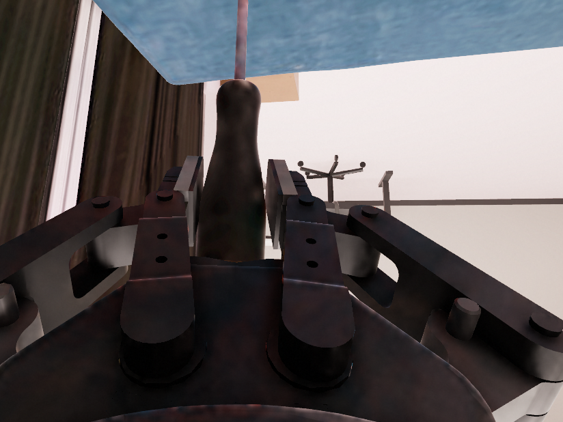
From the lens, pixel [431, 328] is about 0.09 m away.
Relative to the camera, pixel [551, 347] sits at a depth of 0.08 m.
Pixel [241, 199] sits 0.14 m from the camera.
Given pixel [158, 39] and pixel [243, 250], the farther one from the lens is pixel [158, 39].
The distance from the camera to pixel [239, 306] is 0.08 m.
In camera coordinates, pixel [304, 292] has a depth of 0.07 m.
